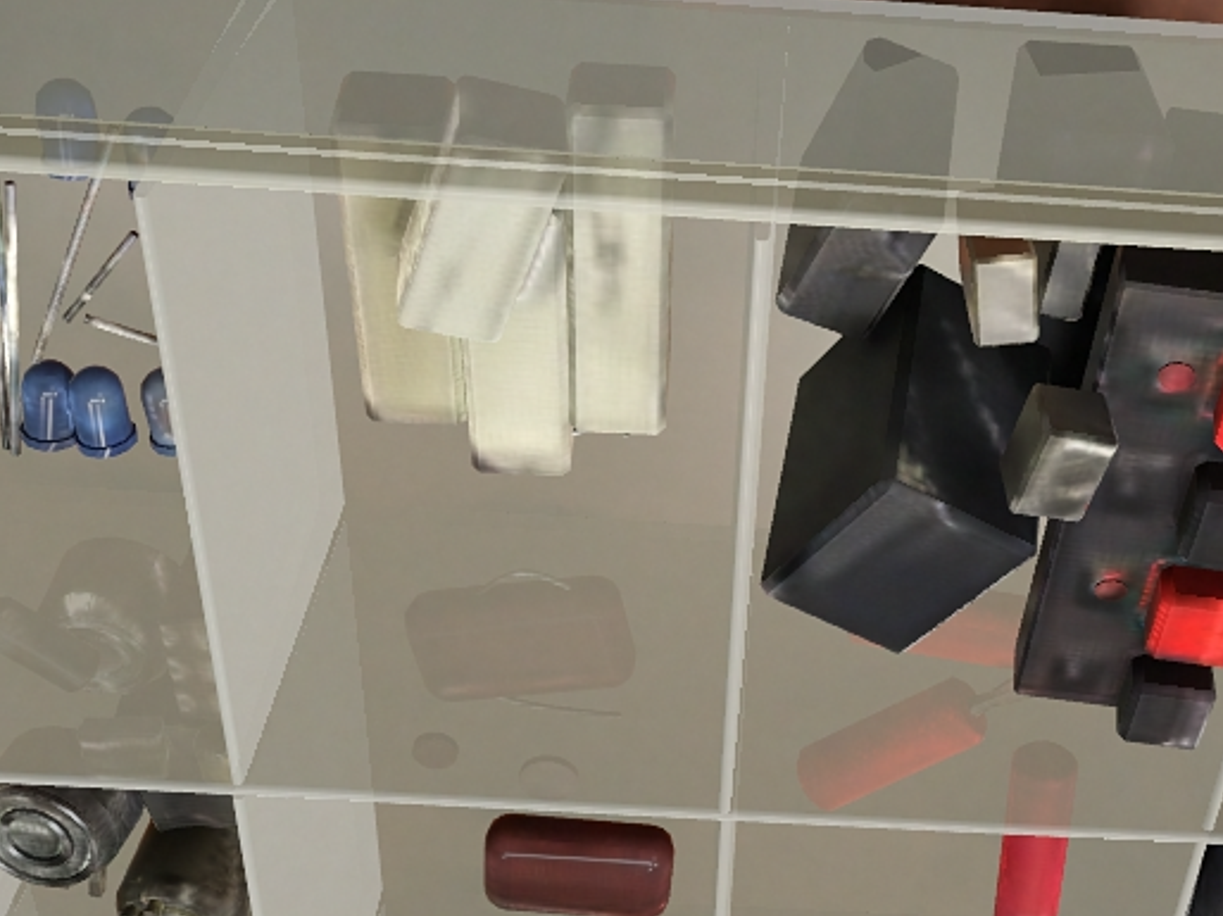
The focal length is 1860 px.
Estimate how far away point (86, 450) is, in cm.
18.2
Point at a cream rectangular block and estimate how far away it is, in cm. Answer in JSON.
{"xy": [605, 374], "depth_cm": 17.8}
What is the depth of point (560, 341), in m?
0.17
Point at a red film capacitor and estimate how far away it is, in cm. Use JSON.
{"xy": [624, 881], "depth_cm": 22.6}
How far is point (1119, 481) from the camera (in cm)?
15.7
